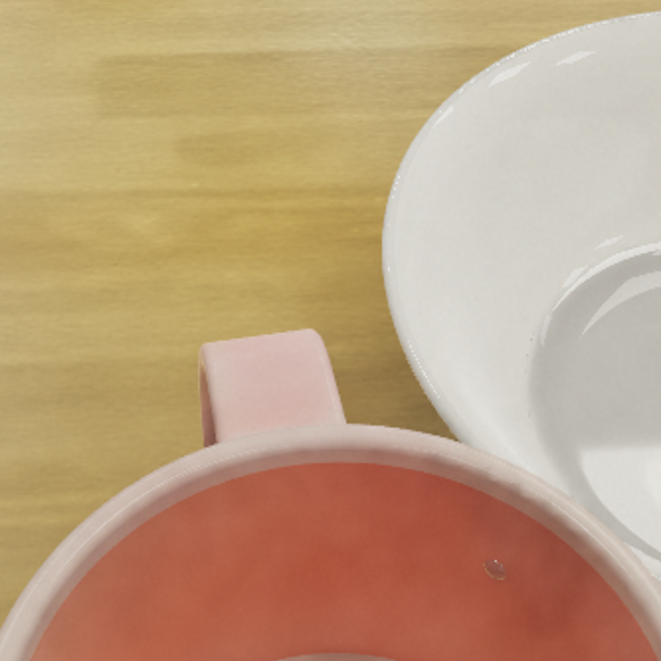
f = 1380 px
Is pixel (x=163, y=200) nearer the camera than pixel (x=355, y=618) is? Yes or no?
No
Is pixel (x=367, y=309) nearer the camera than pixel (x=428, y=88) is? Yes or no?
Yes
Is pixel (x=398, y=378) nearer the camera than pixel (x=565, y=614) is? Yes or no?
No
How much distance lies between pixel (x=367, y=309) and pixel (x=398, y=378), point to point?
Approximately 2cm
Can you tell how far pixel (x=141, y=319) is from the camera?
Approximately 30cm
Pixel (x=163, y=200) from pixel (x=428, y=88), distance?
Approximately 8cm
